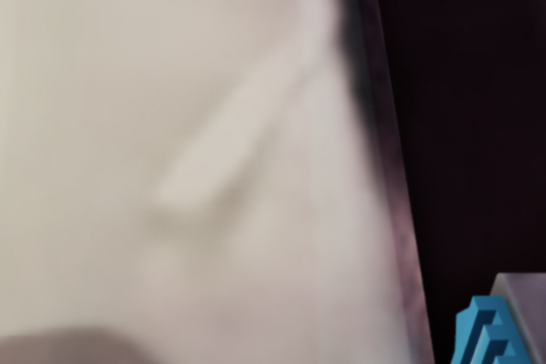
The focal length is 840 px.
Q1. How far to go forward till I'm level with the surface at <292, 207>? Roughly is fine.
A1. 1in

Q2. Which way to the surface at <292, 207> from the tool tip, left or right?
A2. Right

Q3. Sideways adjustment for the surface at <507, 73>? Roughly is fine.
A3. Right: 3in

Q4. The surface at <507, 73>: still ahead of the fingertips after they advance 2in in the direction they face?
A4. Yes

